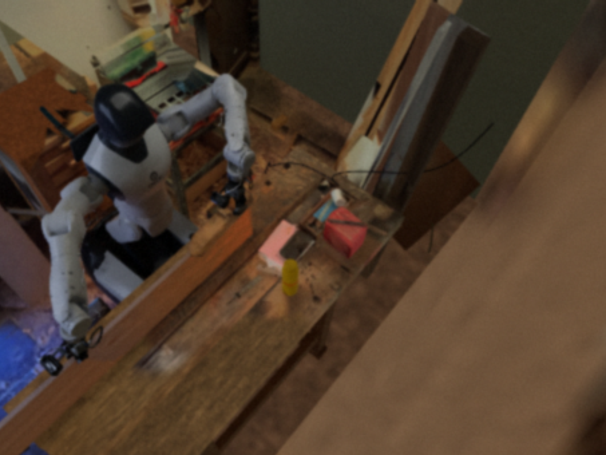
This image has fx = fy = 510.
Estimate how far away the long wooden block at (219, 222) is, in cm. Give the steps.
Real size ≈ 34.5 cm
Edge pixels: (190, 254), (249, 191)
Size in pixels = √((249 - 190)² + (254 - 191)²) = 86 px
Depth = focal length × real size / size in pixels = 510 × 34.5 / 86 = 204.6 cm
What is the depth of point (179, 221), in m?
2.95
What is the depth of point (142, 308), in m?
1.90
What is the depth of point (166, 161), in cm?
202.5
